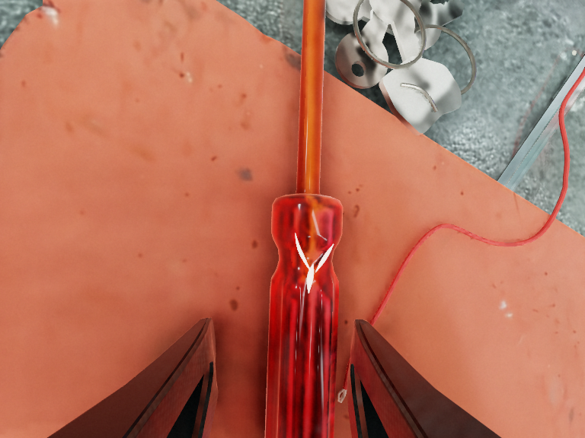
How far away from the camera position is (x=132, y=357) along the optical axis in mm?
98

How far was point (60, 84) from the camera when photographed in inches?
3.72

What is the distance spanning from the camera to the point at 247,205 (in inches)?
4.12

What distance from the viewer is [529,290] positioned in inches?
4.94

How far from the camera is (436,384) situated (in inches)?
4.62

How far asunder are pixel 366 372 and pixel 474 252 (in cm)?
7.2

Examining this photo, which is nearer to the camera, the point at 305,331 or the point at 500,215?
the point at 305,331

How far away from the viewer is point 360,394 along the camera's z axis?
0.087 meters

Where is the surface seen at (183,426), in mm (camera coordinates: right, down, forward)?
(-27, 52, 80)

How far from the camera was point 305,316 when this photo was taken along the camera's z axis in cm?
8.8

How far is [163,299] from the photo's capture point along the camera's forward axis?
100mm

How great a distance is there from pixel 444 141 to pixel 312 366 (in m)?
0.103

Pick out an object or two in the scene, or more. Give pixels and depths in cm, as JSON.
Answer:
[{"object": "thin red wire", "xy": [557, 205], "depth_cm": 12.7}, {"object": "red screwdriver", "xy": [312, 310], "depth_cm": 8.9}]

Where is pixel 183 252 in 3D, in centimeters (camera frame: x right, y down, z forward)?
(-3.4, 1.1, 10.1)

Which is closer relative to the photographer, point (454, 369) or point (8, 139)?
point (8, 139)

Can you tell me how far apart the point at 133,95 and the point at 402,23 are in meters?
0.093

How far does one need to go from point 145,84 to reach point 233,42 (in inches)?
1.20
